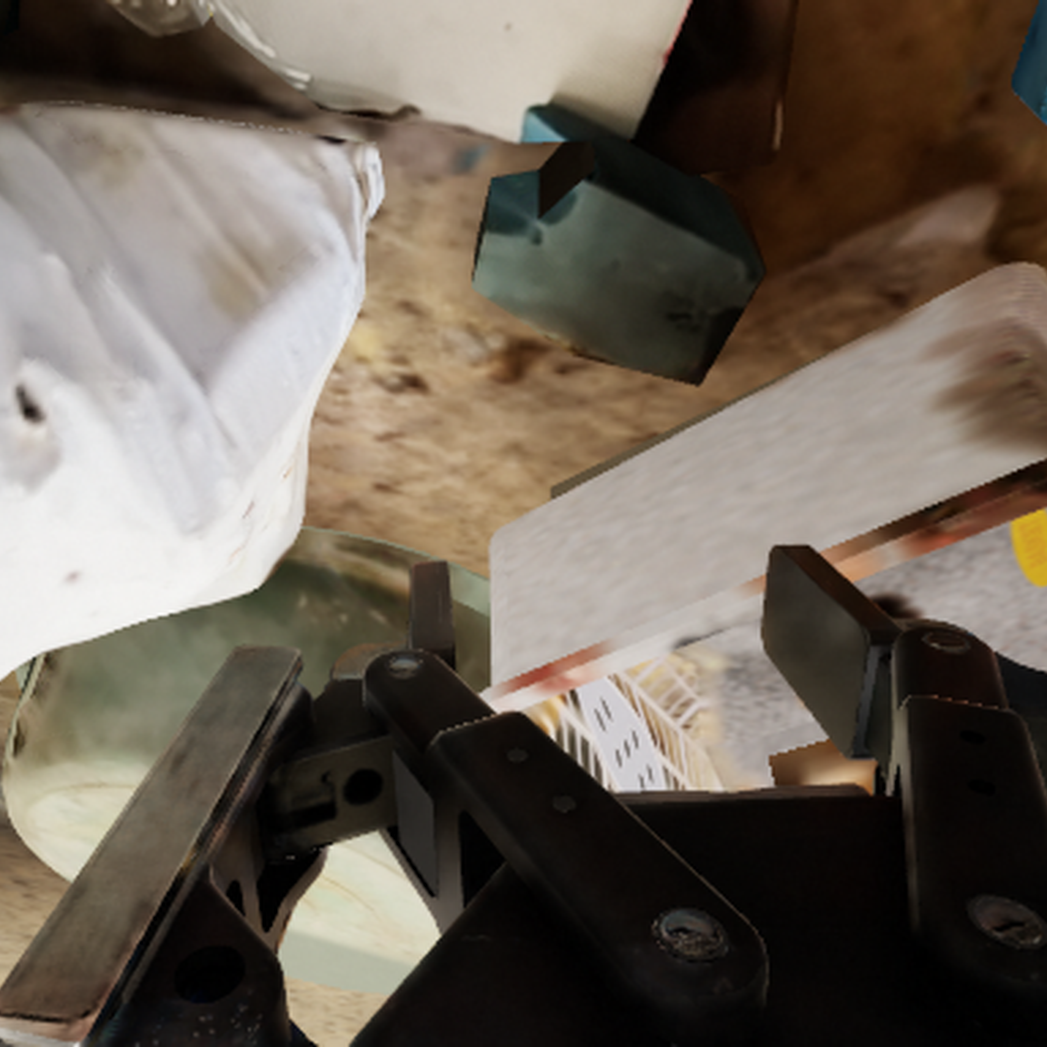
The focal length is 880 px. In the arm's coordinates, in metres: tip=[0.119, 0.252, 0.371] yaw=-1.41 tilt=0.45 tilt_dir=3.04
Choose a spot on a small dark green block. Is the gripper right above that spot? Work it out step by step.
Small dark green block: pixel (590, 282)
Spot straight below the gripper: (569, 48)
Offset right in the picture ≈ 0.016 m
Offset up in the picture ≈ -0.099 m
Picture right, in the arm's axes = (cos(yaw), sin(yaw)) = (cos(-1.41), sin(-1.41)) = (0.160, -0.987)
Picture up, in the arm's axes = (-sin(yaw), cos(yaw)) = (0.987, 0.160)
Move = offset right × picture right + offset up × picture up = 0.016 × (0.160, -0.987) + (-0.099) × (0.987, 0.160) = (-0.095, -0.032) m
Goal = tip + move = (0.119, 0.252) + (-0.095, -0.032) = (0.024, 0.220) m
Distance to move = √((-0.095)² + (-0.032)²) = 0.100 m
Lined up (within 0.02 m)? 0.100 ≥ 0.02, so no
